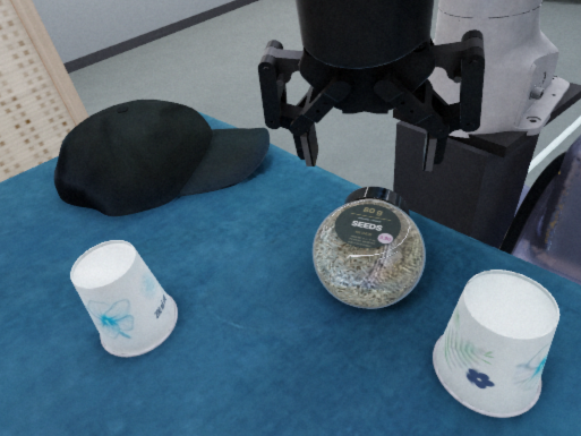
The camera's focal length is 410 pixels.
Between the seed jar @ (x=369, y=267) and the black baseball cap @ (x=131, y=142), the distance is 32.8 centimetres.
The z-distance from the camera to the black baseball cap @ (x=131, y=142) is 48.5 centimetres.
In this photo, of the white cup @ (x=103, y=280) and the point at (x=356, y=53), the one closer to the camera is the point at (x=356, y=53).
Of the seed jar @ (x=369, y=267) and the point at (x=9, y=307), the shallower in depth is the seed jar @ (x=369, y=267).
